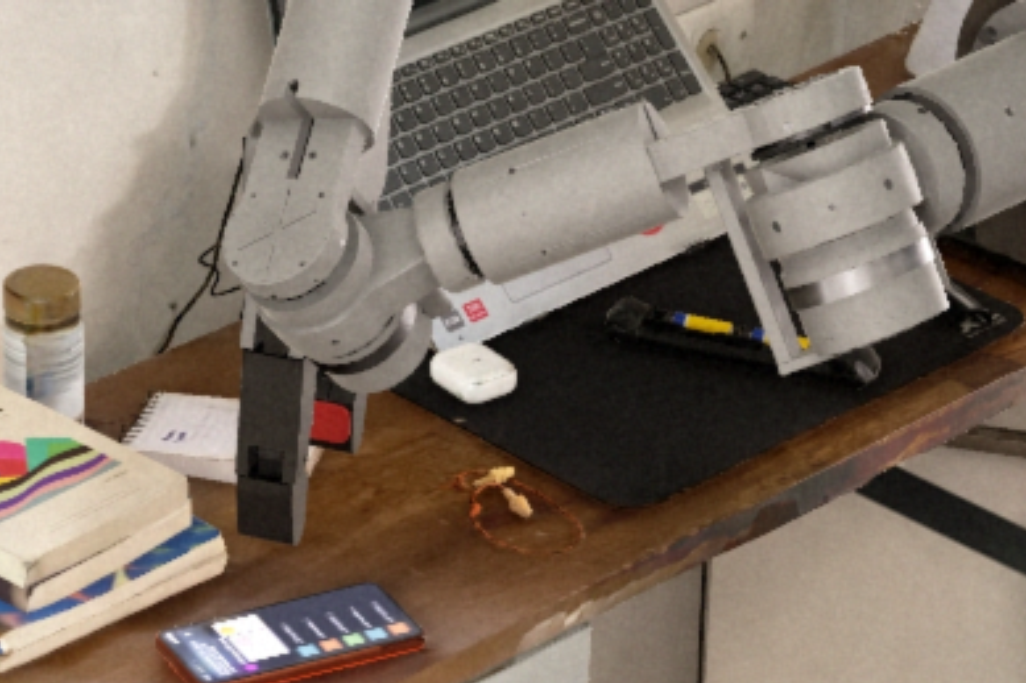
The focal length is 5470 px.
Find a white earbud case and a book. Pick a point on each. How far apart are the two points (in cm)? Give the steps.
White earbud case: at (491, 381), depth ≈ 392.5 cm
Book: at (127, 607), depth ≈ 368.3 cm
Difference across the image ≈ 30.2 cm
Depth difference = 392.5 - 368.3 = 24.2 cm
Total distance = √(difference across the image² + depth difference²) = √(30.2² + 24.2²) = 38.7 cm
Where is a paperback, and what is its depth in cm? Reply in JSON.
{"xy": [77, 576], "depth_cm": 365.9}
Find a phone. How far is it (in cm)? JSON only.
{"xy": [238, 652], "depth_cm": 362.2}
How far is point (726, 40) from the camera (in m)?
4.49
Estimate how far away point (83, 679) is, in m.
3.62
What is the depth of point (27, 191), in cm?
395.6
